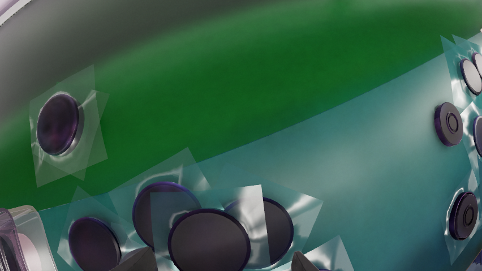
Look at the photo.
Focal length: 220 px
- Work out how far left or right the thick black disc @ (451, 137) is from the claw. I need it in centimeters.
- Roughly 25.9 centimeters to the right for the thick black disc @ (451, 137).
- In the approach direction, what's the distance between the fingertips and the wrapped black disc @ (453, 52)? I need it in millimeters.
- 156 millimeters.
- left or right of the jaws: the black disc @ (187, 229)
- Easy: left.
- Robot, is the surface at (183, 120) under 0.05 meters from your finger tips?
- no
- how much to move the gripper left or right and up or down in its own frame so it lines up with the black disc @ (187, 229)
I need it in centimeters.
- In the end effector's frame, pointing the fingers straight at the black disc @ (187, 229) calls for a shift of 2.9 centimeters to the left and 1.6 centimeters down.
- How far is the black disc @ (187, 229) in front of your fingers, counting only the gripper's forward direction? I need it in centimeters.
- Around 4.1 centimeters forward.
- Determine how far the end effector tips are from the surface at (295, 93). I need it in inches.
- About 6.1 inches straight-line.
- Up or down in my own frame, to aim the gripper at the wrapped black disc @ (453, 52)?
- To aim directly at the wrapped black disc @ (453, 52), the end effector must shift, in its own frame, up.
